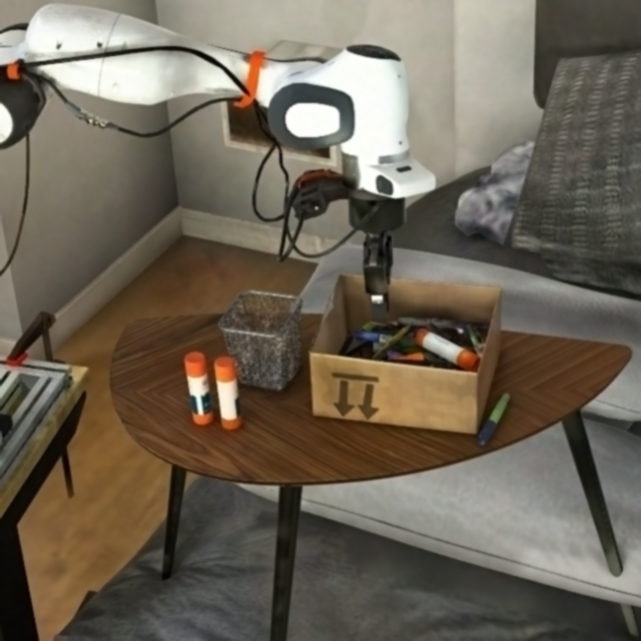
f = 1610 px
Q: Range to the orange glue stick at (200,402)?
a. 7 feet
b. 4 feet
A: a.
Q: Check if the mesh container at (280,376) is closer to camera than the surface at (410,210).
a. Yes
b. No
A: a.
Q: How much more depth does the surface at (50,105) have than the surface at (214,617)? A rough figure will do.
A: 5 feet.
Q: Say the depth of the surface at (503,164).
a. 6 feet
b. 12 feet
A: b.
